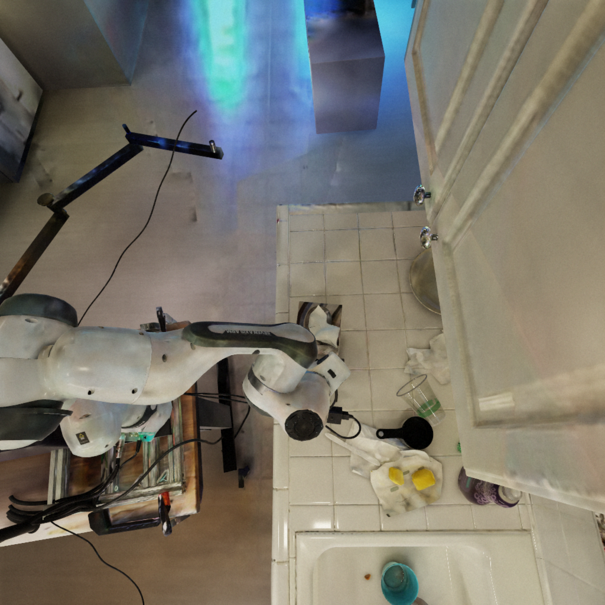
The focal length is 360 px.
Now determine: pixel column 462, row 267 or pixel column 276, row 311, which is farther from the camera? Answer in a sentence. Answer: Pixel column 276, row 311 is the more distant one.
What distance separates the clear cup seen at column 429, row 409 from the camera, in cm? Tell me briefly. Answer: Close to 91cm.
How far is the teal cup seen at column 398, row 588 away from the clear cup seen at column 429, row 409, in cm? Answer in a sentence. Answer: I get 53cm.
How far off is the black measuring cup seen at column 417, row 439 from pixel column 31, row 424, in cm? Tell me briefly. Answer: approx 83cm
Depth to the black measuring cup seen at column 417, row 439, please. (Unit: cm) Tell me briefly. Answer: 94cm, roughly.
Camera distance of the teal cup seen at column 398, row 588, in cm? Answer in a sentence. Answer: The teal cup seen at column 398, row 588 sits about 99cm away.
Please tell me the depth of pixel column 31, row 424 as seen from the camera. (Unit: cm) Tell me briefly. Answer: About 47cm from the camera.
how far away is pixel column 287, row 440 from the camera in this shot
(Unit: cm) Tell me briefly. Answer: Around 96cm.
